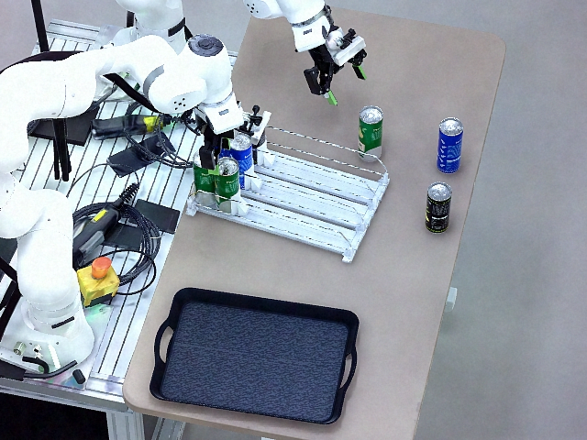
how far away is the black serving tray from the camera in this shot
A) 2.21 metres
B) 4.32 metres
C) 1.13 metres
B

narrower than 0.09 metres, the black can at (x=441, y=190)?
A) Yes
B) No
A

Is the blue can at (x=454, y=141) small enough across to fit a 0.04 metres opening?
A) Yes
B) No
B

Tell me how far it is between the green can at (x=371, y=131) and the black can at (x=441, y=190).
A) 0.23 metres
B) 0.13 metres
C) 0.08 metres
A

